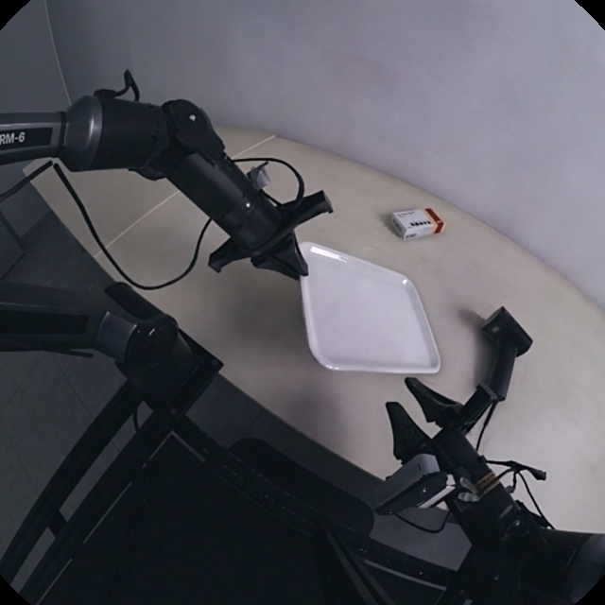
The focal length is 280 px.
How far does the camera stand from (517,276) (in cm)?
55.3

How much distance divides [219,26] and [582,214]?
1.21 meters

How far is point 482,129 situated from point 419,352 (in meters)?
0.55

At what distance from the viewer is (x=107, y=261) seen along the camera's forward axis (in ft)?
1.73

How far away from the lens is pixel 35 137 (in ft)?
0.29

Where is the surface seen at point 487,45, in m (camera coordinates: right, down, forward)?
(0.395, -0.549, 0.321)

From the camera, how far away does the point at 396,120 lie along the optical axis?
23.64 inches

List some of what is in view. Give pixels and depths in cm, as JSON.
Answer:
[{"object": "white tray", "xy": [386, 320], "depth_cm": 42.0}, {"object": "black barcode scanner", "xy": [513, 342], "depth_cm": 40.0}]

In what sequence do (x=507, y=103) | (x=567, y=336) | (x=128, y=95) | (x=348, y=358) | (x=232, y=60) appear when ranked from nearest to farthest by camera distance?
(x=348, y=358) → (x=507, y=103) → (x=567, y=336) → (x=232, y=60) → (x=128, y=95)

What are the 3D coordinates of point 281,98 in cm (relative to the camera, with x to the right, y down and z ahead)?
(-6.8, -64.7, 72.7)

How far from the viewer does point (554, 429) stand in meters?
0.35

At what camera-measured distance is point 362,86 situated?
574mm

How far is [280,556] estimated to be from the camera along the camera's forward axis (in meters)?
0.27

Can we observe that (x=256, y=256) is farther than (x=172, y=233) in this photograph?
No

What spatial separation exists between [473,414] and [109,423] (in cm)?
47.7

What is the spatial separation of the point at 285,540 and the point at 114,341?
1.077ft

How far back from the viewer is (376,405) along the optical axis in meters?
0.39

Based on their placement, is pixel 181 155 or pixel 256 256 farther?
pixel 256 256
